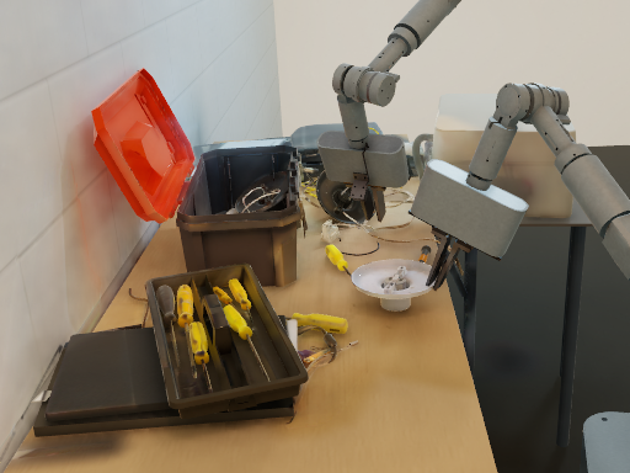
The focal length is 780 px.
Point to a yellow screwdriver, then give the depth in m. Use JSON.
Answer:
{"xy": [199, 340], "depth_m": 1.084}

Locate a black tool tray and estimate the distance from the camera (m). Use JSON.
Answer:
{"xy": [225, 355], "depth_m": 1.065}

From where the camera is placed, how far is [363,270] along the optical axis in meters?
1.308

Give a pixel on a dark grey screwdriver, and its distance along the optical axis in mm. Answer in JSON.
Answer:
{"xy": [166, 301], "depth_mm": 1203}

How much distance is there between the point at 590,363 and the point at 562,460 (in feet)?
1.682

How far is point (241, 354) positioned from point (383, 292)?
0.271m

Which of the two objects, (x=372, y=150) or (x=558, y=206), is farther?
(x=558, y=206)

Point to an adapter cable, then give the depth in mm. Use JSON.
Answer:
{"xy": [331, 344], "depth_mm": 1149}

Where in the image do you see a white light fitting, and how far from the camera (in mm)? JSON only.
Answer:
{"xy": [409, 278], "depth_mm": 1280}

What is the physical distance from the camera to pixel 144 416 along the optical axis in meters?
0.993

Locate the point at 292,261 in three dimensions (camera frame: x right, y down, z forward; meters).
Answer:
(-0.040, 0.044, 1.366)

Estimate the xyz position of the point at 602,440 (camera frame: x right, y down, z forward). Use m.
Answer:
(0.574, 0.407, 1.553)

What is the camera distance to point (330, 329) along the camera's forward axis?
3.933ft

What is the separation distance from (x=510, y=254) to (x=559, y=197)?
152.9cm

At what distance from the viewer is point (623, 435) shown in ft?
5.132

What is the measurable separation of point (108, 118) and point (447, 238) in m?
0.640

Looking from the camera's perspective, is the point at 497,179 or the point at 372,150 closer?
the point at 372,150

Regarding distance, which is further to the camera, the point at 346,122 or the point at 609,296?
the point at 609,296

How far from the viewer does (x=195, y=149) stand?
2129mm

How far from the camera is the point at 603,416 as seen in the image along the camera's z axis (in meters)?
1.625

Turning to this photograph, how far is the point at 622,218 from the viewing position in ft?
3.071

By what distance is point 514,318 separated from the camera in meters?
2.762
